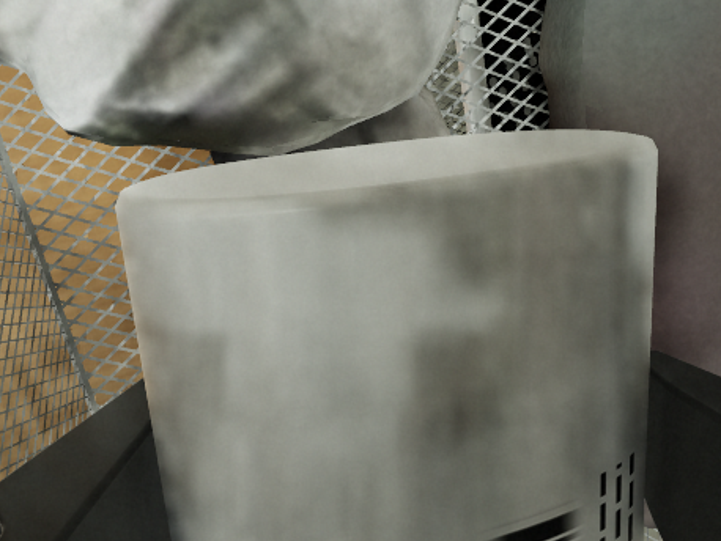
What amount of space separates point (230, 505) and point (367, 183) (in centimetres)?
3.2

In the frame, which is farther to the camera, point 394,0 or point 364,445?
point 394,0

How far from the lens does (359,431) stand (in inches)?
3.08

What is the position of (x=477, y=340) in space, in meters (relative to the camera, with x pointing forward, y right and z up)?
(0.080, 0.011, -0.006)

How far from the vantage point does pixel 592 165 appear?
3.24 inches

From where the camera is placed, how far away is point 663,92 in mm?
249

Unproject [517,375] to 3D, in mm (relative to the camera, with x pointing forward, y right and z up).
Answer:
(83, 15, -10)

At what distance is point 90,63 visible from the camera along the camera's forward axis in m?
0.190

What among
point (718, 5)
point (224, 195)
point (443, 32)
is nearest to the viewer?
point (224, 195)

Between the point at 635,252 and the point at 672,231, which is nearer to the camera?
the point at 635,252

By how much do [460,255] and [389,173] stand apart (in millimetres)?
10

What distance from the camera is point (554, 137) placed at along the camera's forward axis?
3.89 inches

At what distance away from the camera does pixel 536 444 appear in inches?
3.37

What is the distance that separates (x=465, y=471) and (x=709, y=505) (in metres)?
0.028

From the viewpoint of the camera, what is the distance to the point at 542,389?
85 millimetres

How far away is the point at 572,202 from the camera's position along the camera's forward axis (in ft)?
0.268

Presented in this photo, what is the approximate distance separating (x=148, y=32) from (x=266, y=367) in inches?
5.35
